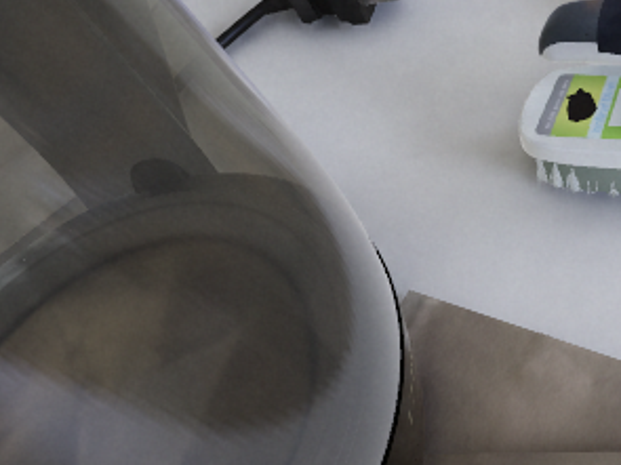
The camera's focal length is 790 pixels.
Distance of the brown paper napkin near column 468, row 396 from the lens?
Estimated at 23.1 centimetres.
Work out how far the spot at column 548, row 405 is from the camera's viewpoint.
21.9 centimetres, roughly.
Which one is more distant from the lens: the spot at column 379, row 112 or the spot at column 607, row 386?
The spot at column 379, row 112 is further away.
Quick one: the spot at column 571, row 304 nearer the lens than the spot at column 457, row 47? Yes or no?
Yes.
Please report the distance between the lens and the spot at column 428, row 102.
31.3 centimetres.
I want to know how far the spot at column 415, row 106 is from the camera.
31.5 centimetres, roughly.
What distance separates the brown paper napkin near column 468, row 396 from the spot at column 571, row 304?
About 4.3 centimetres, straight-line.
